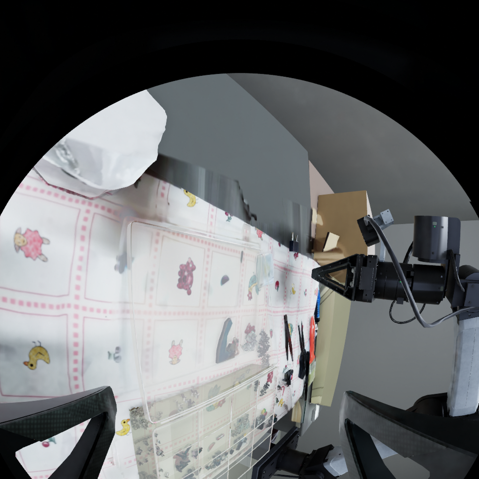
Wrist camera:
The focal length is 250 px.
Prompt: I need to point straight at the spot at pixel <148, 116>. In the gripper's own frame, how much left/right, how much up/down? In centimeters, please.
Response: left by 6.9 cm, then up by 16.6 cm

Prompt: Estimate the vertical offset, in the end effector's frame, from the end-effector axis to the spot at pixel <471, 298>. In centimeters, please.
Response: down by 1.4 cm

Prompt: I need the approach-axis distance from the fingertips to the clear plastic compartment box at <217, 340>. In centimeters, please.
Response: around 17.3 cm

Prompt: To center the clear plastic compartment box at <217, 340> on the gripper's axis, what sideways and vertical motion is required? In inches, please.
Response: left by 0.7 in, then down by 2.1 in

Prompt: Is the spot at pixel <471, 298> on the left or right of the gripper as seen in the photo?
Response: right

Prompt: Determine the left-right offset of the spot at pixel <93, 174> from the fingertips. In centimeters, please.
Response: left by 9.6 cm

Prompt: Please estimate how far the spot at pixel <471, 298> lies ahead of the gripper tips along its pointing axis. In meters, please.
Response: around 0.132 m

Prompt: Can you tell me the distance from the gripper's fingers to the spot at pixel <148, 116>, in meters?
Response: around 0.210 m

